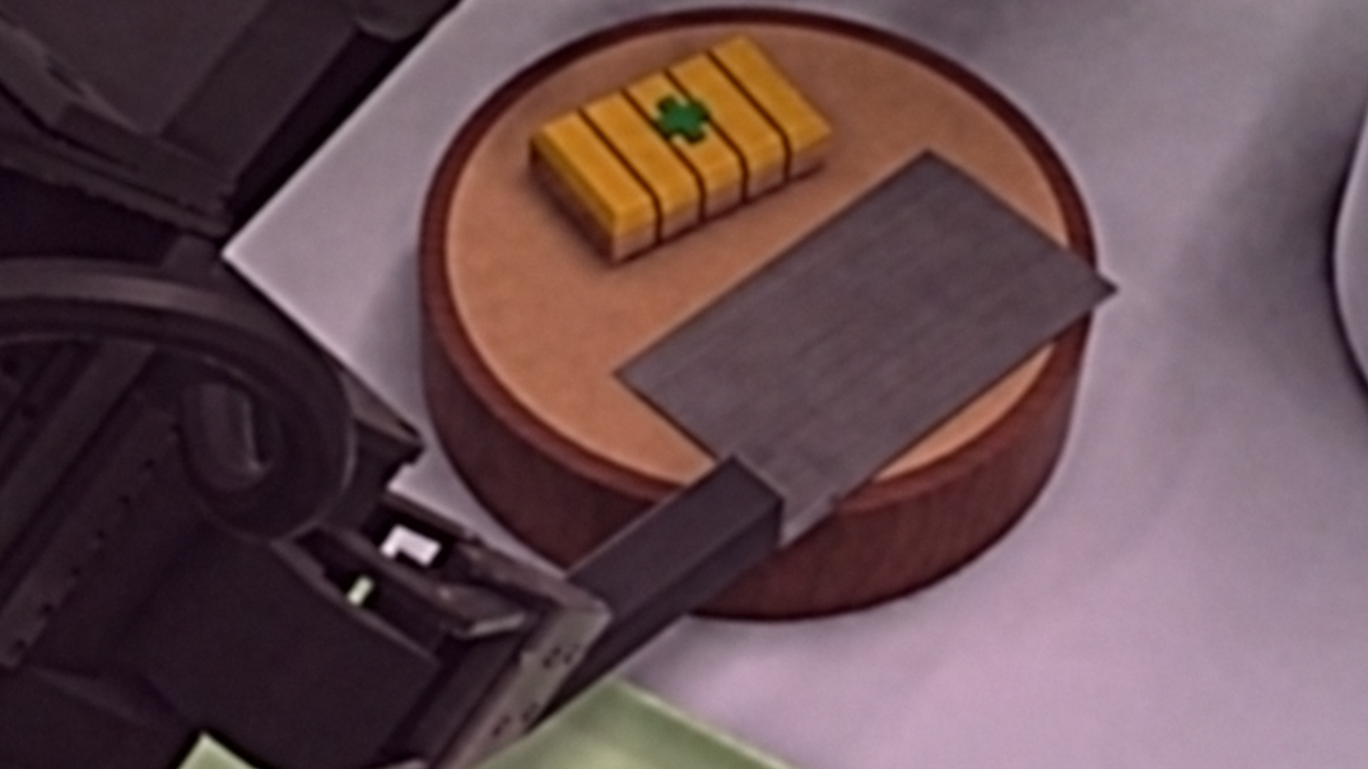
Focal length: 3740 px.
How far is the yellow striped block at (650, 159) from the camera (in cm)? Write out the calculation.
Physical span ≈ 5.4 cm
Edge pixels: (561, 202), (795, 91)
Span in the image = sqrt((795 - 561)^2 + (202 - 91)^2) = 259 px
Depth = focal length * physical span / span in the image = 3740 * 5.4 / 259 = 78.0 cm
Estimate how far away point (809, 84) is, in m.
0.798
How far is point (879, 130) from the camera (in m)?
0.790
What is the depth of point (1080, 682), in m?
0.751
